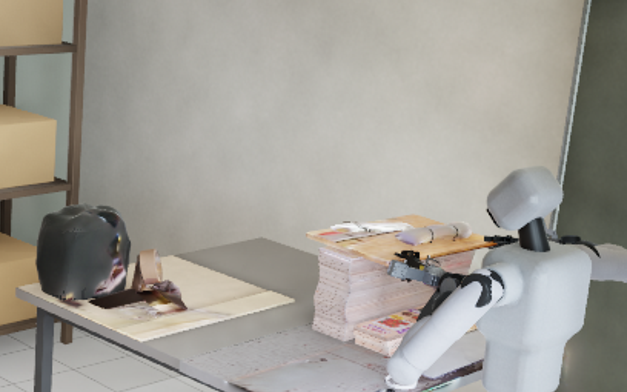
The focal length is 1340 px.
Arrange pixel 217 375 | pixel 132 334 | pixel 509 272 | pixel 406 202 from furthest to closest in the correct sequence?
pixel 406 202 → pixel 132 334 → pixel 217 375 → pixel 509 272

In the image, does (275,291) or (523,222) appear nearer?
(523,222)

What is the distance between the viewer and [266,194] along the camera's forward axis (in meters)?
5.541

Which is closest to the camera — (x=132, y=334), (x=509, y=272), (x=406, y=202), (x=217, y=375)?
(x=509, y=272)

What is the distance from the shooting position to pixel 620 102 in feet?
13.888

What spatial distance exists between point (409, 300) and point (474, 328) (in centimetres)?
21.3

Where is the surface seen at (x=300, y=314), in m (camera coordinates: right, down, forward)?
(-0.039, 0.357, 4.022)

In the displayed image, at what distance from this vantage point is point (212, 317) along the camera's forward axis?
3.901 metres

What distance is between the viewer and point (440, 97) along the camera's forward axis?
489.9cm

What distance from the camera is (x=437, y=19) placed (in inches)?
191.61

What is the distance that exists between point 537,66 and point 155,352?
1778mm

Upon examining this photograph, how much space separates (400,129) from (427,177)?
214 mm

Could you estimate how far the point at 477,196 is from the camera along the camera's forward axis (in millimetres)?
4842

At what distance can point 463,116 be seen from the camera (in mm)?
4841

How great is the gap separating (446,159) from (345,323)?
1.273 metres

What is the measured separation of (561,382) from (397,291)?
2.817ft

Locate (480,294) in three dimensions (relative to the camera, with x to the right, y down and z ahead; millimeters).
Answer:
(394, 233, 3166)

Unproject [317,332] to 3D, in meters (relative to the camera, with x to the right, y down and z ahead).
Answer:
(0.011, 0.397, 3.873)

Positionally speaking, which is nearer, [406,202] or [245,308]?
[245,308]

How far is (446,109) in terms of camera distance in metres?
4.887

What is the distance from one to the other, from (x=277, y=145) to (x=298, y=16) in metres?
0.537

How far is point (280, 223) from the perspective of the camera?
5509 mm

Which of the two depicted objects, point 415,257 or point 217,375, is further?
point 415,257
